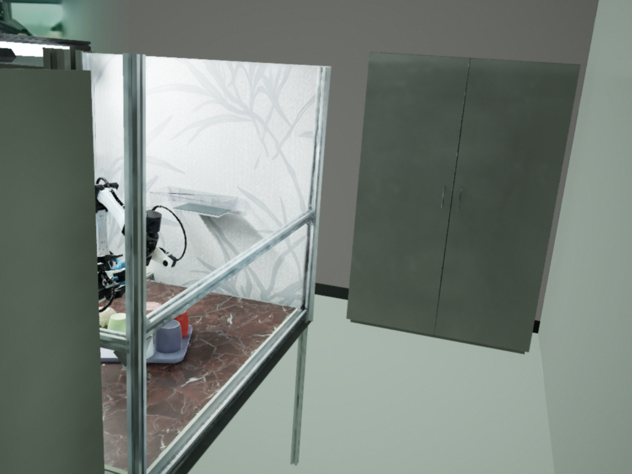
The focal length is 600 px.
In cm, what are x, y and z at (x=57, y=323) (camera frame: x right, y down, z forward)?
(-41.4, 13.8, 96.0)

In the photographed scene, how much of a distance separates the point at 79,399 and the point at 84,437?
82 millimetres

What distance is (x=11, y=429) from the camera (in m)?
0.895

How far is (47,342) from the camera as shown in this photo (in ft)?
3.101

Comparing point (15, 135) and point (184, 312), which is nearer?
point (15, 135)

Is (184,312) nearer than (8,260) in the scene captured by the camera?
No

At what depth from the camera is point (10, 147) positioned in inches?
32.11

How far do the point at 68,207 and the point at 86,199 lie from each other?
44mm

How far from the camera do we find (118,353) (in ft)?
4.061

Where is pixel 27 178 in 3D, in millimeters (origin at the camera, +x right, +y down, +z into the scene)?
(-410, -83, 854)

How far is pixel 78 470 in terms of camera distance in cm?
107.2

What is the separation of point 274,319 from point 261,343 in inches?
8.48

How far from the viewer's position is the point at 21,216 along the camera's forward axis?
0.854 metres

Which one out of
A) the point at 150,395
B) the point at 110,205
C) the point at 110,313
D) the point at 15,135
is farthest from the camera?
the point at 110,205

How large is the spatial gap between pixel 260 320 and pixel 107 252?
2.131 feet

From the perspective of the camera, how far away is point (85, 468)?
109.1 centimetres

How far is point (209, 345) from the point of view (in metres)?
2.029

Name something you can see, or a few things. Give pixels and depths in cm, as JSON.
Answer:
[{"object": "lilac tray", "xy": [173, 358], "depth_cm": 192.4}, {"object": "clear bin", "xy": [174, 195], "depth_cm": 253.5}]
